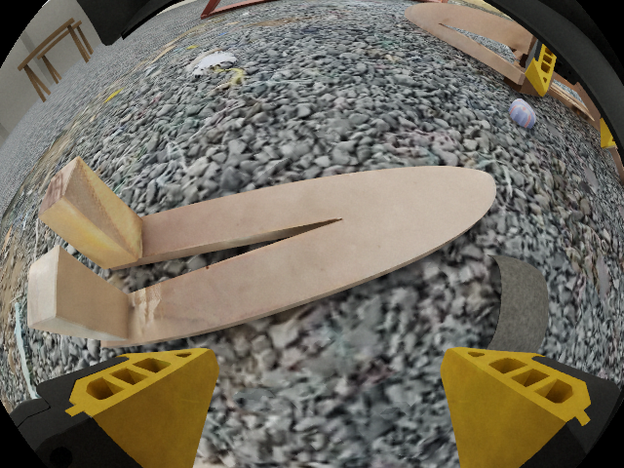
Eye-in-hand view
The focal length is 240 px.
Which is more close to camera, the white jagged-edged scrap at 208,62 or the spot at pixel 548,195?
The spot at pixel 548,195 is closer to the camera.
How far from the camera would you say the spot at pixel 499,414 is?
1.6 inches or so.
Give me the depth of the spot at pixel 280,370.
The depth is 6.5 inches.
How far is the spot at pixel 132,291 from me, looking through this camera?
That's 7.9 inches.
is the spot at pixel 370,98 further away than 8 inches from cam
yes
What's the camera depth reading for the spot at pixel 90,136?
I'd estimate 14.6 inches.
What's the camera's distance to the spot at pixel 175,322?
Looks like 6.6 inches.
Kindly provide the distance between the white jagged-edged scrap at 208,62 and the spot at pixel 499,414.
Somewhere around 23.1 inches.
